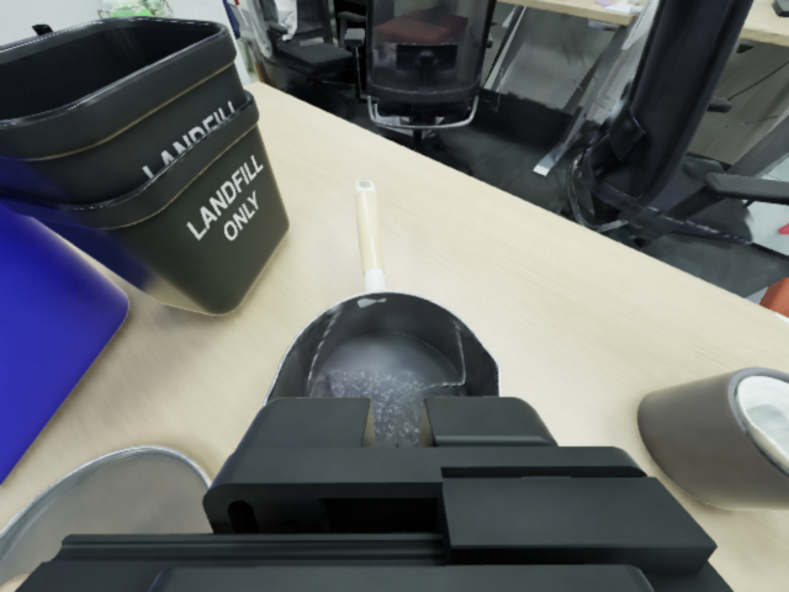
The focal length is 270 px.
The lateral correction needed for the spot at <746, 465> is to the right.
The distance from the fingertips to the black landfill bin at pixel <77, 79> is 37.1 cm.
The gap from the gripper tips to the spot at <359, 386> is around 12.4 cm.
In the gripper frame, the spot at <746, 465>'s up/down displacement from the approach line is 4.3 cm down.
From the hand's current position, the spot at <43, 398> is to the left.
Only counting the approach direction, the spot at <43, 398> is forward of the fingertip plane by 8.3 cm.
